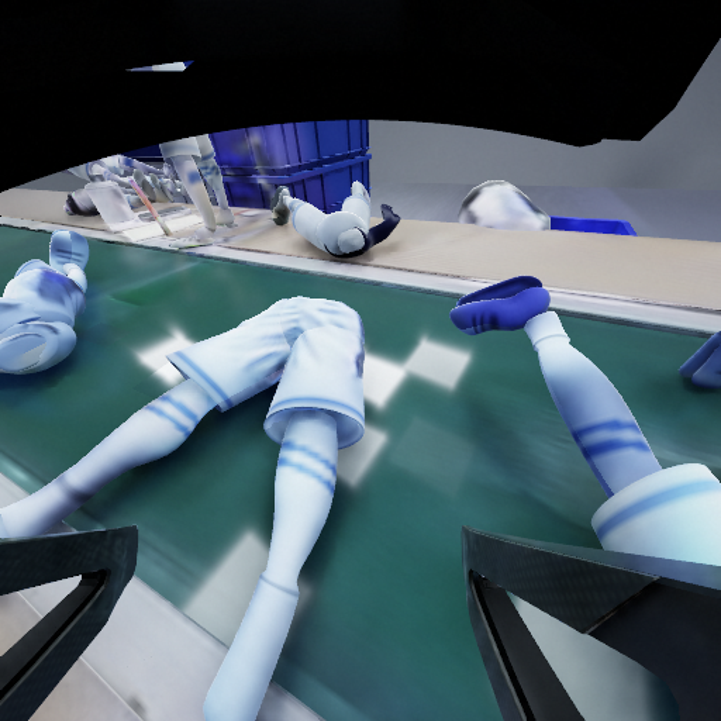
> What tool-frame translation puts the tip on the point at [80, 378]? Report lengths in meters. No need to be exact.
left: 0.29 meters / up: 0.06 meters / forward: 0.22 meters
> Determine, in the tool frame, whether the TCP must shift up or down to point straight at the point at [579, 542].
down
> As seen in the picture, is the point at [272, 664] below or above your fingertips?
below
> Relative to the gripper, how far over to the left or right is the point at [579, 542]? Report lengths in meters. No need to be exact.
right: 0.16 meters
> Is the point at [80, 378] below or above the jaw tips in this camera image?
above
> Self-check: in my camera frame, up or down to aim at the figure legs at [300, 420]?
up
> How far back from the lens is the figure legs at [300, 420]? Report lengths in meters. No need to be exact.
0.19 meters
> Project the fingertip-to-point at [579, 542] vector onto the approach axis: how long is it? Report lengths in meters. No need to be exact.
0.10 meters
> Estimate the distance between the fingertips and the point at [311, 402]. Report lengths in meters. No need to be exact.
0.11 meters
